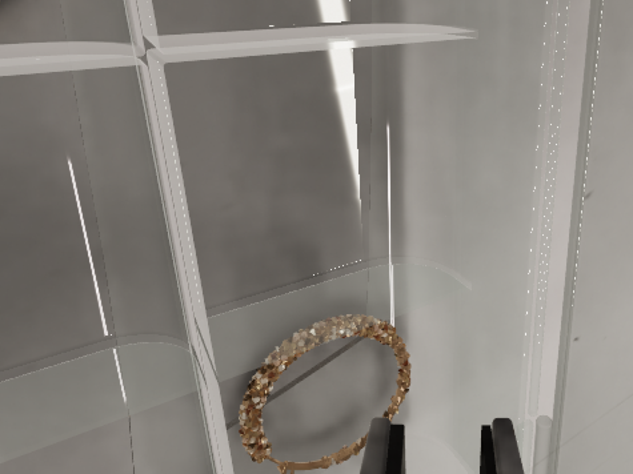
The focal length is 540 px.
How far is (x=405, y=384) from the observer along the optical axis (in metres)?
0.15

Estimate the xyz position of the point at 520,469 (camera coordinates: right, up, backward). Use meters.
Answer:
(0.041, -0.044, -0.104)

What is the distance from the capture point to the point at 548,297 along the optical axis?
0.18 meters

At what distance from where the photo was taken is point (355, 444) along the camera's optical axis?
15.8cm

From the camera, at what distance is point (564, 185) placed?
0.525ft

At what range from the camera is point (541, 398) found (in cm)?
19.8

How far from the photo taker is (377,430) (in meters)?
0.12

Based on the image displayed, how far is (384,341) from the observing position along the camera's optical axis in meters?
0.14

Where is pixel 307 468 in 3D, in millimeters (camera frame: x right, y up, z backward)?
(1, -59, -154)

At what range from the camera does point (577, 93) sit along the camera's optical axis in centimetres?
14.7

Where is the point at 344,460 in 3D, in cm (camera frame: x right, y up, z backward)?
(1.1, -5.9, -15.8)

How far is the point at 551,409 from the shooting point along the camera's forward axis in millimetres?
203
